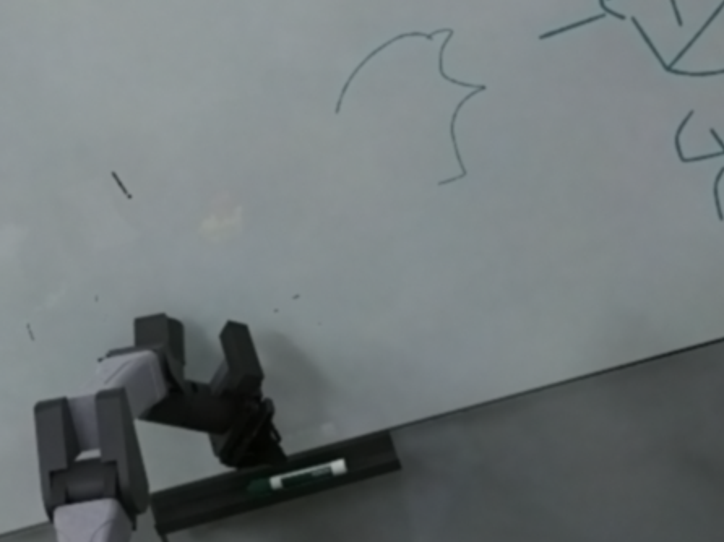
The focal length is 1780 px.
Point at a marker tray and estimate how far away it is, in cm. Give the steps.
Location: (362, 458)
Edges: (156, 515), (395, 449)
Span in pixels = √((395 - 156)² + (515 - 449)²) = 248 px
True span ≈ 30.6 cm
Depth = focal length × true span / span in pixels = 1780 × 30.6 / 248 = 219.6 cm
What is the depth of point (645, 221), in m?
2.151
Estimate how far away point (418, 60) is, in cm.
202.2
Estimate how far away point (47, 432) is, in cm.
174.6
